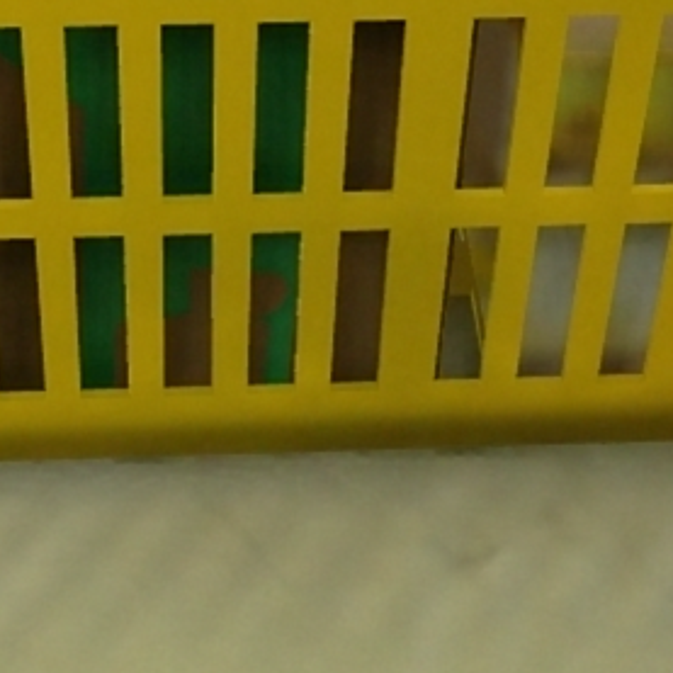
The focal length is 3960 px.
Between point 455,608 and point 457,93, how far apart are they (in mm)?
98

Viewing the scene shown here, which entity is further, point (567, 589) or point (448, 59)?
point (567, 589)

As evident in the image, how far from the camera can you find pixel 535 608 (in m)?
0.674

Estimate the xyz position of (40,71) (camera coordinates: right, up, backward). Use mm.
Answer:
(-46, 41, -610)

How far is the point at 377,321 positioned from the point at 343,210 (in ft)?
0.115

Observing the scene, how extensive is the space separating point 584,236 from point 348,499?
0.068m

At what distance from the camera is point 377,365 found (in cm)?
68.1

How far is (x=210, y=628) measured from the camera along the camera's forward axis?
0.666 meters

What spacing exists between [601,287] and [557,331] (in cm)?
1.9

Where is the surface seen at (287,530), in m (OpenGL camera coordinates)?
(-0.008, -0.033, -0.683)

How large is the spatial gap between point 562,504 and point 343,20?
12.1 cm

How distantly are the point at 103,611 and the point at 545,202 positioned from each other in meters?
0.102

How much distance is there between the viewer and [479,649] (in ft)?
2.188

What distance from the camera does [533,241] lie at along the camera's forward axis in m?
0.653

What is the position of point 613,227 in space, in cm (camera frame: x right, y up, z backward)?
(4.5, 1.8, -65.2)

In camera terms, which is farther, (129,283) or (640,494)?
(640,494)

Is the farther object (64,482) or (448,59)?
(64,482)

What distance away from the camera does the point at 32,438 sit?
2.239ft

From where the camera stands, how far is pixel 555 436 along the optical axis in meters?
0.696

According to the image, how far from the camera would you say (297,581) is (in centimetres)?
67.5

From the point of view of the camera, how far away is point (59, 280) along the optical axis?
650mm
